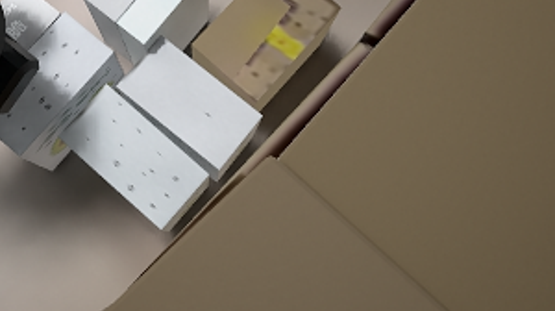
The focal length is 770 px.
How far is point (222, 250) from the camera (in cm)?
47.3
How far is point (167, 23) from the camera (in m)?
0.774
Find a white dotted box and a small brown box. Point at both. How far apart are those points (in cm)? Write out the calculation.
White dotted box: pixel (154, 161), depth ≈ 74.6 cm
Small brown box: pixel (254, 62), depth ≈ 78.3 cm
Offset in the image plane ≈ 13.7 cm
Depth offset = 78.3 − 74.6 = 3.7 cm
Straight-line distance = √(offset in the image plane² + depth offset²) = √(13.7² + 3.7²) = 14.2 cm
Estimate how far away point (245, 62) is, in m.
0.782
